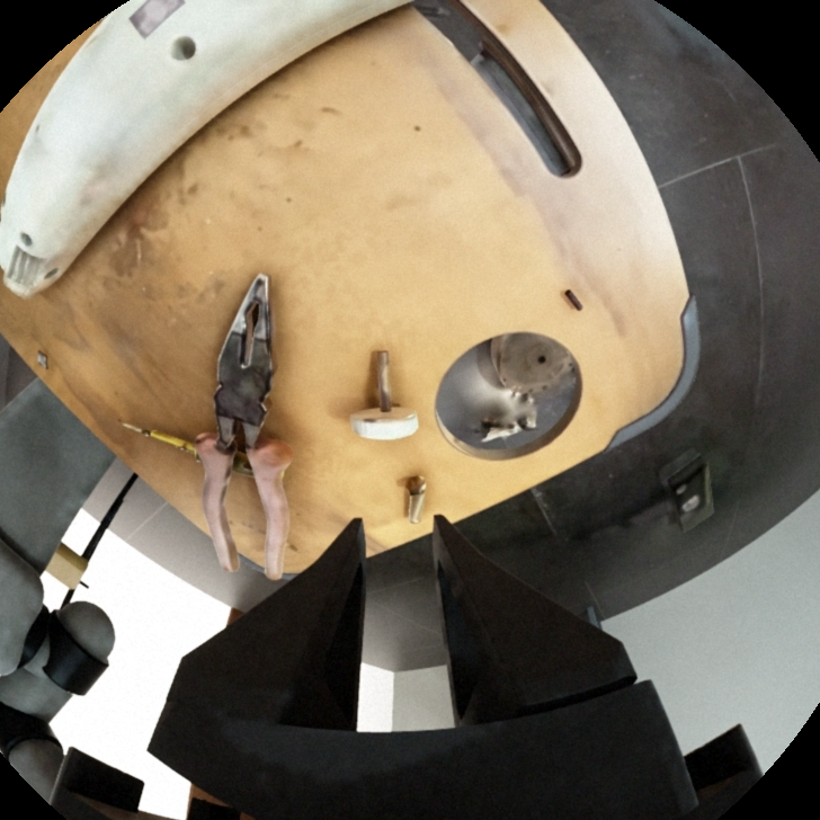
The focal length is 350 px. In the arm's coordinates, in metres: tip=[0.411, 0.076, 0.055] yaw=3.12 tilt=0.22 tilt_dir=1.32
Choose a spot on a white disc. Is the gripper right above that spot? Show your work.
White disc: pixel (392, 424)
Spot straight below the gripper: (401, 431)
Offset right in the picture ≈ -0.004 m
Offset up in the picture ≈ 0.004 m
Picture right, in the arm's axes = (cos(yaw), sin(yaw)) = (cos(3.12), sin(3.12)) = (-1.000, 0.022)
Picture up, in the arm's axes = (-sin(yaw), cos(yaw)) = (-0.022, -1.000)
Move = offset right × picture right + offset up × picture up = -0.004 × (-1.000, 0.022) + 0.004 × (-0.022, -1.000) = (0.004, -0.004) m
Goal = tip + move = (0.411, 0.076) + (0.004, -0.004) = (0.415, 0.072) m
Length of the move = √(0.004² + (-0.004)²) = 0.006 m
Lined up (within 0.02 m)? 0.006 < 0.02, so yes
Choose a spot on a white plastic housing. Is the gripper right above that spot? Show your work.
White plastic housing: pixel (69, 208)
Spot straight below the gripper: (401, 431)
Offset right in the picture ≈ -0.125 m
Offset up in the picture ≈ 0.123 m
Picture right, in the arm's axes = (cos(yaw), sin(yaw)) = (cos(3.12), sin(3.12)) = (-1.000, 0.022)
Picture up, in the arm's axes = (-sin(yaw), cos(yaw)) = (-0.022, -1.000)
Move = offset right × picture right + offset up × picture up = -0.125 × (-1.000, 0.022) + 0.123 × (-0.022, -1.000) = (0.122, -0.126) m
Goal = tip + move = (0.411, 0.076) + (0.122, -0.126) = (0.533, -0.050) m
Length of the move = √(0.122² + (-0.126)²) = 0.175 m
Lined up (within 0.02 m)? 0.175 ≥ 0.02, so no
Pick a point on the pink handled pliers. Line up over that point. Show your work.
Pink handled pliers: pixel (237, 397)
Spot straight below the gripper: (401, 431)
Offset right in the picture ≈ -0.078 m
Offset up in the picture ≈ 0.015 m
Picture right, in the arm's axes = (cos(yaw), sin(yaw)) = (cos(3.12), sin(3.12)) = (-1.000, 0.022)
Picture up, in the arm's axes = (-sin(yaw), cos(yaw)) = (-0.022, -1.000)
Move = offset right × picture right + offset up × picture up = -0.078 × (-1.000, 0.022) + 0.015 × (-0.022, -1.000) = (0.078, -0.017) m
Goal = tip + move = (0.411, 0.076) + (0.078, -0.017) = (0.489, 0.059) m
Length of the move = √(0.078² + (-0.017)²) = 0.080 m
Lined up before moving (within 0.02 m)? 0.080 ≥ 0.02, so no
